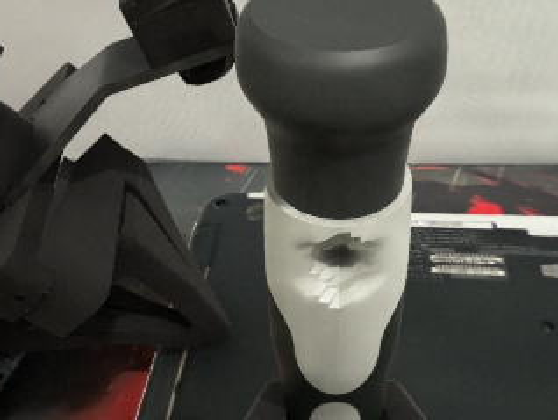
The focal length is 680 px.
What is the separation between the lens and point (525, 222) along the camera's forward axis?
0.336 meters

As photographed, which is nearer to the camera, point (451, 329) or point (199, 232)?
point (451, 329)

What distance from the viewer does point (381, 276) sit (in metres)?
0.070

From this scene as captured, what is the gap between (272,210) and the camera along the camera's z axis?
6.7 cm

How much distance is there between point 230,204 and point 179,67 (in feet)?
0.528

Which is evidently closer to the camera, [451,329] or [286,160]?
[286,160]

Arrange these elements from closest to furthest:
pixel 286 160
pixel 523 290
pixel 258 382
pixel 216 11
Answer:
pixel 286 160 → pixel 216 11 → pixel 258 382 → pixel 523 290

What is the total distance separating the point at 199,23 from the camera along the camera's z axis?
171mm

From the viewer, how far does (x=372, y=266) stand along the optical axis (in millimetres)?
69

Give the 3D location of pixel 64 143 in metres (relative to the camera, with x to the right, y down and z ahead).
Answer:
(-0.057, -0.018, 0.183)

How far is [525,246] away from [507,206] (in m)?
0.060

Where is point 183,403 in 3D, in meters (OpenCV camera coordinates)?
(-0.034, 0.069, 0.252)

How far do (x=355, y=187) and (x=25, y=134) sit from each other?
0.539 feet

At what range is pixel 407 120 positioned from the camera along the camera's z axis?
5.5 cm

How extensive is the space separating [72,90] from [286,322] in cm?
14.4

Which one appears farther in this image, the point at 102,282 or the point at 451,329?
the point at 451,329

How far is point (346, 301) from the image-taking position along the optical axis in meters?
0.071

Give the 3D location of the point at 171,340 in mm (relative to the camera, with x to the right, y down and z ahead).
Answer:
(-40, 48, 258)

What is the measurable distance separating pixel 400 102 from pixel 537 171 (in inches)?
13.84

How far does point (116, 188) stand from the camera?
212 millimetres

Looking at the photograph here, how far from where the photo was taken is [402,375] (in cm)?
25.1

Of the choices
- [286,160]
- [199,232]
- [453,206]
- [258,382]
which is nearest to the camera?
[286,160]

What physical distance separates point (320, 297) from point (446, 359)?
19.9 centimetres
